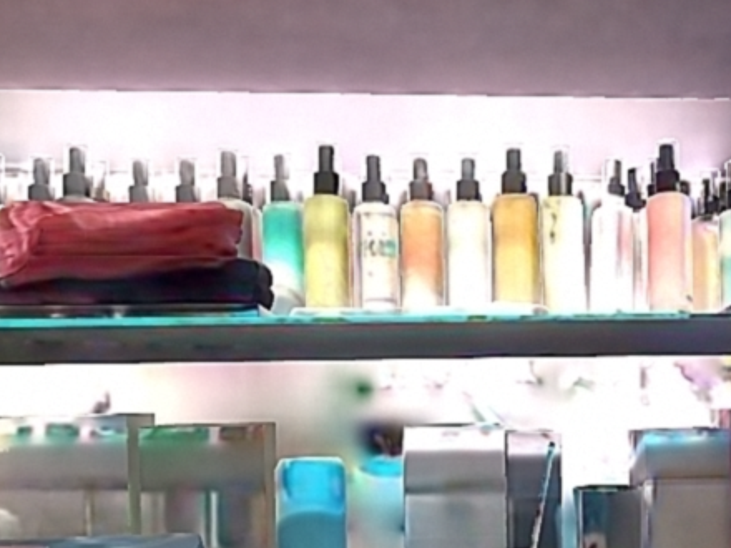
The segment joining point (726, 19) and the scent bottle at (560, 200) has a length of 7.6 inches.
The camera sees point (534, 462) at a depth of 31.1 inches.
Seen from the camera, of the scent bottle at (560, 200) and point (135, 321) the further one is the scent bottle at (560, 200).
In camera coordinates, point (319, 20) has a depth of 29.8 inches.
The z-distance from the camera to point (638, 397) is 34.5 inches.
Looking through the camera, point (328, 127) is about 36.2 inches away.
